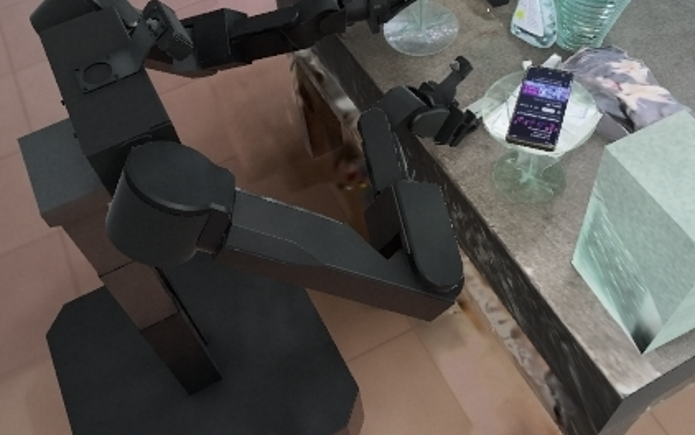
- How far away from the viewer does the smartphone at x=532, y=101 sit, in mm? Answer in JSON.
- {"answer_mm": 1033}
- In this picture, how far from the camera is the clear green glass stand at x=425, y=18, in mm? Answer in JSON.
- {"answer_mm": 1372}
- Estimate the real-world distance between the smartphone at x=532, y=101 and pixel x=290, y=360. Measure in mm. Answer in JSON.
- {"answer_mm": 864}
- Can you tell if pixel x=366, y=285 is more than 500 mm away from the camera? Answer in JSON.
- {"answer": true}
